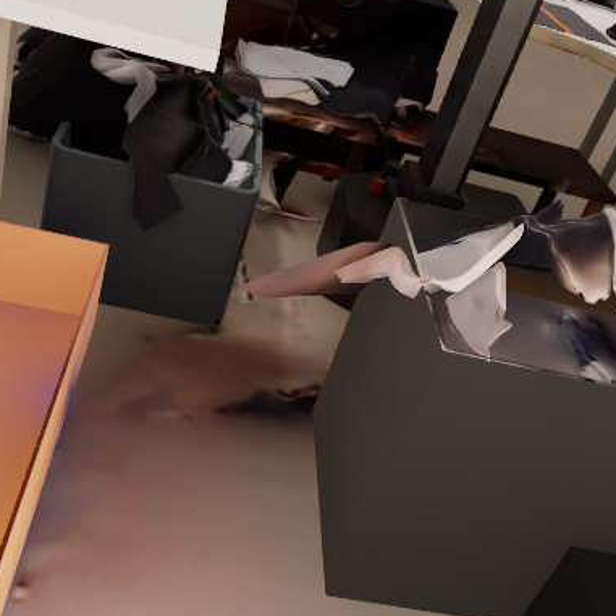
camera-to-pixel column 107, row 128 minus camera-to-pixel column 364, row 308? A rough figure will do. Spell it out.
twenty-six centimetres
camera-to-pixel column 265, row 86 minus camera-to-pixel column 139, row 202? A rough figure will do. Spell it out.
sixty centimetres
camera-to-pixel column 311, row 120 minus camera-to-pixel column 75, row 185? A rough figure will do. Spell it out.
sixty-three centimetres
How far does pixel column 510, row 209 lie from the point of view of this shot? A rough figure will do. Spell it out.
two hundred thirty-four centimetres
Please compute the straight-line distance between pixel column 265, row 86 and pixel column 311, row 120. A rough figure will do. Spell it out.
seventeen centimetres
